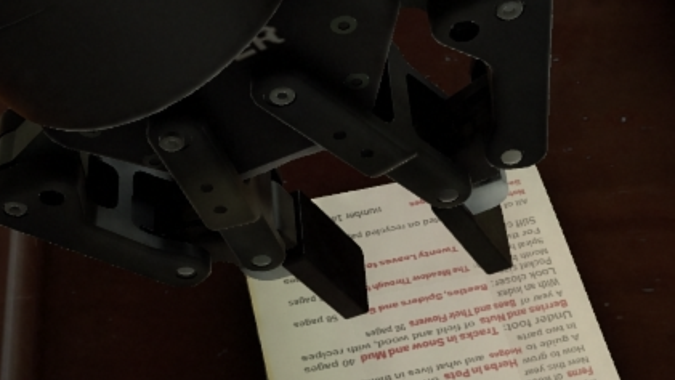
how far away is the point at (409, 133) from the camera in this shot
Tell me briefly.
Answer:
Close to 9.9 inches.
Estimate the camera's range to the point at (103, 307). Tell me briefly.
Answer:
The camera is 17.8 inches from the point at (103, 307).
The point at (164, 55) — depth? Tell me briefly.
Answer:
Looks like 7.5 inches.
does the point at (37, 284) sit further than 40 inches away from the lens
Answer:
No.
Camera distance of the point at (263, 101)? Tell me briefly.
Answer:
Close to 9.0 inches.
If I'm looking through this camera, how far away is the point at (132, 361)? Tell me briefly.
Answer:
Looks like 17.3 inches.
